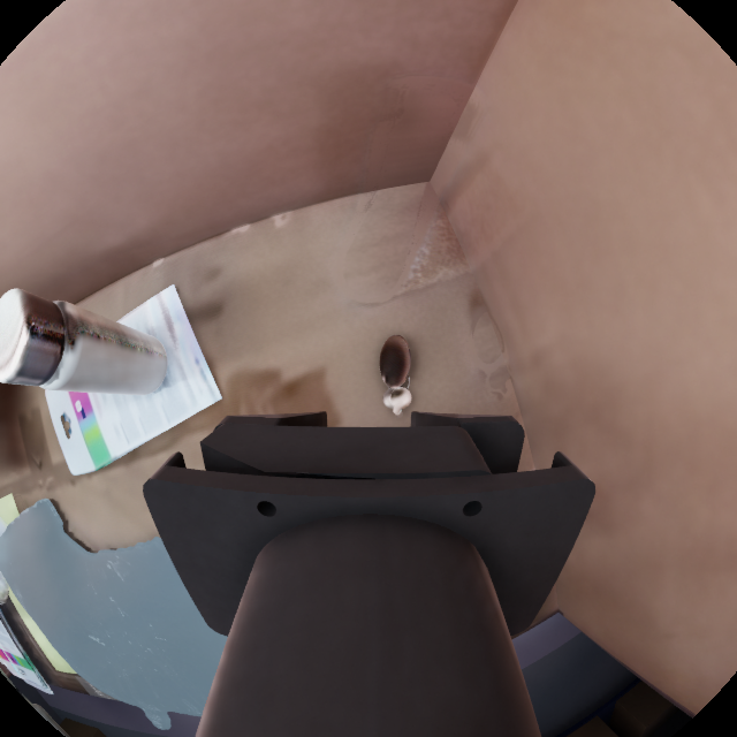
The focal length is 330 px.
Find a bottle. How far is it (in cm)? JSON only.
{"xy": [142, 361], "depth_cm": 24.6}
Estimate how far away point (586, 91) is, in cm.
11.5
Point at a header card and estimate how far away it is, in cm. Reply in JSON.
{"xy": [113, 424], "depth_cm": 28.6}
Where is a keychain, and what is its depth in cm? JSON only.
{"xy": [394, 369], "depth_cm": 31.0}
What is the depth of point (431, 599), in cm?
4.0
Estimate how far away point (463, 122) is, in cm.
24.1
